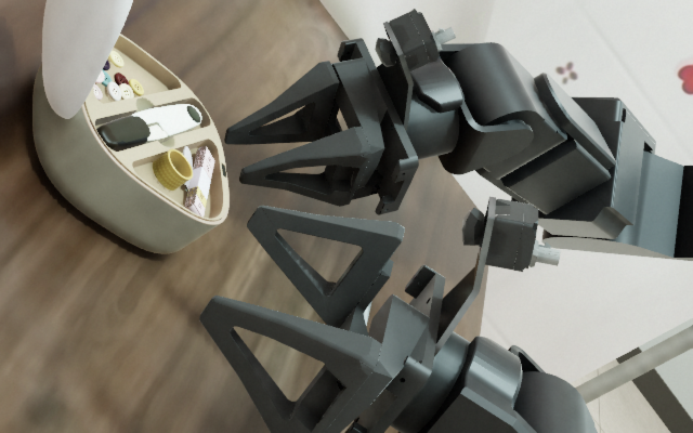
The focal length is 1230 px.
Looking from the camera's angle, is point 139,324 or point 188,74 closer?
point 139,324

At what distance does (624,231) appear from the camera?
106.1 cm

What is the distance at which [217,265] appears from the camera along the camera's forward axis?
2.450ft

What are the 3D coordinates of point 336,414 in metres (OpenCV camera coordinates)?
(-0.005, 0.088, 0.543)

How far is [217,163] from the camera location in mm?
723

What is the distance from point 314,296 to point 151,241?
3.72 inches

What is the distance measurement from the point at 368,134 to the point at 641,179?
395mm

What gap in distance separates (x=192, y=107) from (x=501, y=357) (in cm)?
24.9

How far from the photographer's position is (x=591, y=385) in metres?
1.378

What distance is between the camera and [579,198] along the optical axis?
0.991 m

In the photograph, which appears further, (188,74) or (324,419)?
(188,74)

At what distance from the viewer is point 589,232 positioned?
103.2 centimetres

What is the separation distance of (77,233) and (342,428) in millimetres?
190

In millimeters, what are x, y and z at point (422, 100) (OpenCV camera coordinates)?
(49, -75, 789)

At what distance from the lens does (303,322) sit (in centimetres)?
54.8

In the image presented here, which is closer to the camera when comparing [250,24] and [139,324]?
[139,324]

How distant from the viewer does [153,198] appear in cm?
64.5
